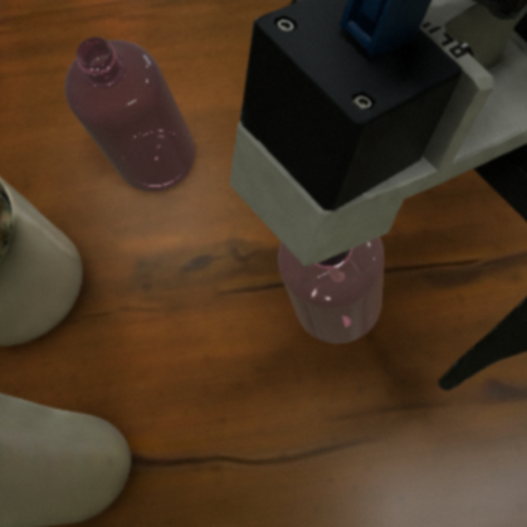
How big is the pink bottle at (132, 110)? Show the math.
Real size: about 12.2 cm
Edge pixels: (82, 43), (182, 178)
Apparent size = sqrt((182 - 82)^2 + (178 - 43)^2) = 168 px
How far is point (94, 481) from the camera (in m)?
0.427
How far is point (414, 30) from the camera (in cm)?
12.4
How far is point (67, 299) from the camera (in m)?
0.499
